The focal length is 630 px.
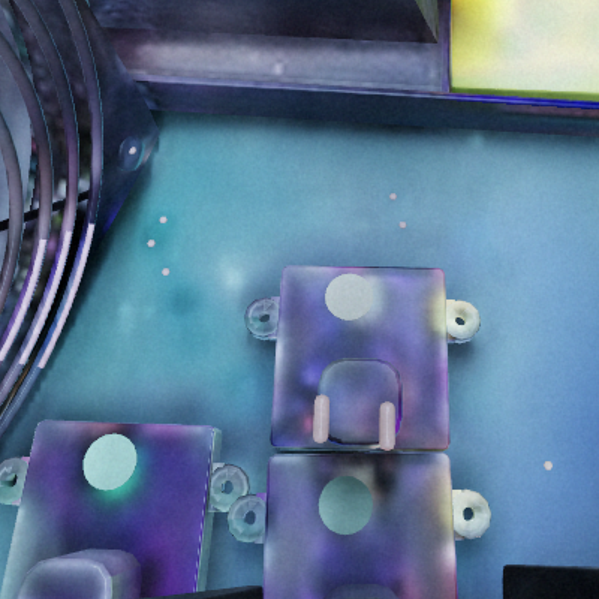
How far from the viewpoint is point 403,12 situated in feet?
0.436

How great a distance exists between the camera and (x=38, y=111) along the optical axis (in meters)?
0.106

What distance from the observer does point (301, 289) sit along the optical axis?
134 mm

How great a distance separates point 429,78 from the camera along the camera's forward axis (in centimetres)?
13.8

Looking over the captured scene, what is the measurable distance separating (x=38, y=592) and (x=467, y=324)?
0.087 meters

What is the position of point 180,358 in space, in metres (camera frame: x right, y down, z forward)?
(-0.025, 0.012, 0.141)

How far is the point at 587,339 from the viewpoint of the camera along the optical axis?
0.132m

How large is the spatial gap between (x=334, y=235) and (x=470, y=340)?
0.126 feet

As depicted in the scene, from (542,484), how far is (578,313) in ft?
0.120

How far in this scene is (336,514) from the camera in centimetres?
12.1

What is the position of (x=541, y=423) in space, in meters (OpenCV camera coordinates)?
(0.050, 0.025, 0.129)

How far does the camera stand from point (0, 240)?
13.4 centimetres

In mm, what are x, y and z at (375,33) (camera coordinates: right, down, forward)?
(18, -62, 140)

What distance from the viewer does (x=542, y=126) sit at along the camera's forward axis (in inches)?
5.56

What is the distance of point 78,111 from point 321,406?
0.245ft

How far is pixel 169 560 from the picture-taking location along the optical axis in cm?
12.3

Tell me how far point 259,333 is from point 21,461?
5.1 cm

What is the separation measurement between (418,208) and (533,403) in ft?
0.163
